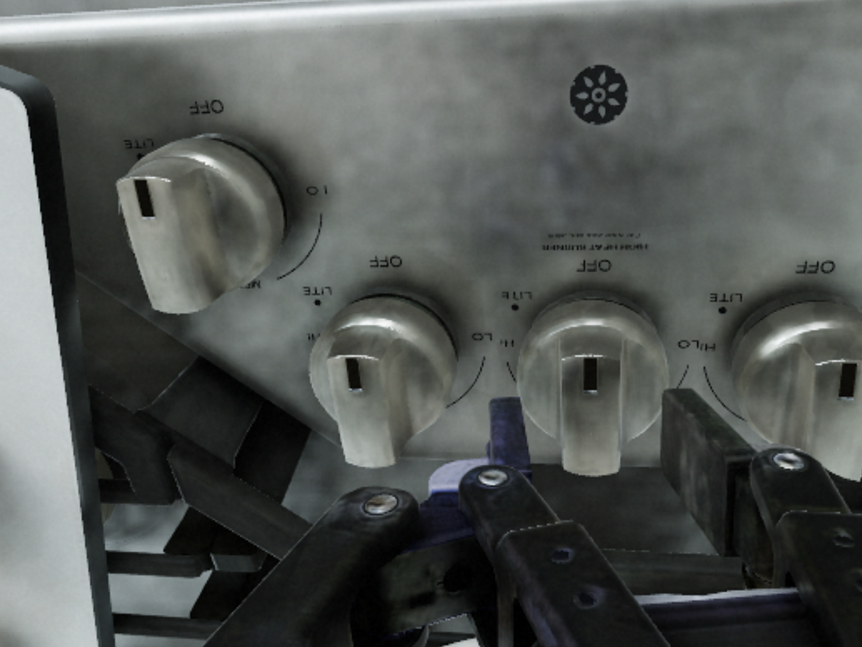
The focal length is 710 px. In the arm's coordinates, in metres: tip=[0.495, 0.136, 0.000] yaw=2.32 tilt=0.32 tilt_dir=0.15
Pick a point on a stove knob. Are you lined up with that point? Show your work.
Stove knob: pixel (601, 356)
Where the gripper would land: (589, 391)
Gap right in the picture ~ 0.002 m
Gap up in the picture ~ 0.010 m
Picture right, in the arm's axes = (cos(yaw), sin(yaw)) = (cos(2.32), sin(2.32)) = (-0.681, 0.732)
Picture up, in the arm's axes = (-sin(yaw), cos(yaw)) = (-0.732, -0.681)
Move = gap right * picture right + gap up * picture up = 0.002 * (-0.681, 0.732) + 0.010 * (-0.732, -0.681) = (-0.009, -0.005) m
New position = tip + move = (0.495, 0.136) + (-0.009, -0.005) = (0.486, 0.131) m
Distance to move = sqrt((-0.009)**2 + (-0.005)**2) = 0.010 m
Lined up (within 0.02 m)? 0.010 < 0.02, so yes
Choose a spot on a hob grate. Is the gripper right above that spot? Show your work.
Hob grate: pixel (190, 421)
Where the gripper would land: (589, 391)
Gap right in the picture ~ -0.126 m
Gap up in the picture ~ -0.036 m
Picture right, in the arm's axes = (cos(yaw), sin(yaw)) = (cos(2.32), sin(2.32)) = (-0.681, 0.732)
Picture up, in the arm's axes = (-sin(yaw), cos(yaw)) = (-0.732, -0.681)
Move = gap right * picture right + gap up * picture up = -0.126 * (-0.681, 0.732) + (-0.036) * (-0.732, -0.681) = (0.112, -0.068) m
New position = tip + move = (0.495, 0.136) + (0.112, -0.068) = (0.607, 0.068) m
Distance to move = sqrt(0.112**2 + (-0.068)**2) = 0.131 m
Lined up (within 0.02 m)? 0.131 >= 0.02, so no
